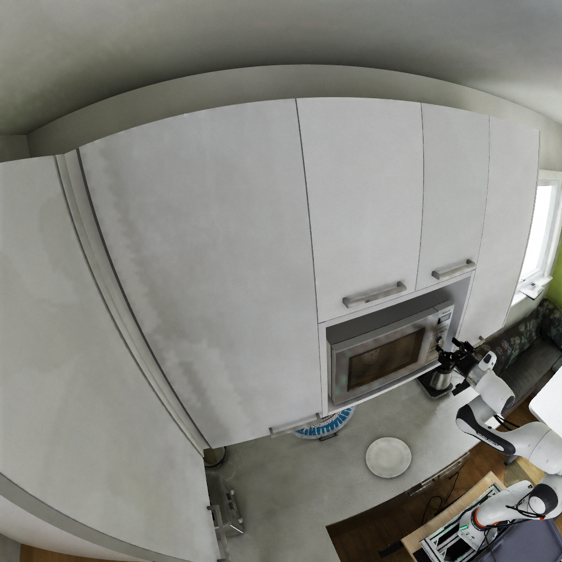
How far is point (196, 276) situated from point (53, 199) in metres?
0.301

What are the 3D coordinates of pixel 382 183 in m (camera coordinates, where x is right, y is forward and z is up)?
(0.216, 0.535, 0.207)

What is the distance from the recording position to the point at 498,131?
55.1cm

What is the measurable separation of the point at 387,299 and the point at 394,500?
49.22 inches

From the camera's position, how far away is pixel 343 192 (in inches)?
20.51

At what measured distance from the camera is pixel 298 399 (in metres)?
0.769

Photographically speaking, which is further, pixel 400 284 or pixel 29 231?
pixel 400 284

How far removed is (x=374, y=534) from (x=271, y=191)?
2207 millimetres

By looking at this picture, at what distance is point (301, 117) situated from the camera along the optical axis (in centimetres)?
43.3

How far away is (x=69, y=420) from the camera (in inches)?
9.52

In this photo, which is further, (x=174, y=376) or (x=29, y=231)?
(x=174, y=376)

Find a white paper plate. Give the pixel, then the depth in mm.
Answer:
[385, 460], 1073 mm

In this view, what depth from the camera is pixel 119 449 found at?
0.327 meters

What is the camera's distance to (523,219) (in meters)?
0.747

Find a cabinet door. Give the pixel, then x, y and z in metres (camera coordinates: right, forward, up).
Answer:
(450, 179), at (0.429, 0.577, 0.258)

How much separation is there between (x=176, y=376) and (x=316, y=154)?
0.580m

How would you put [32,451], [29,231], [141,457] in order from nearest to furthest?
[32,451]
[29,231]
[141,457]

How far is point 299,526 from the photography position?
2.802ft

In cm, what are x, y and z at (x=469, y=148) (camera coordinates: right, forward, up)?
(49.7, 55.2, 34.9)
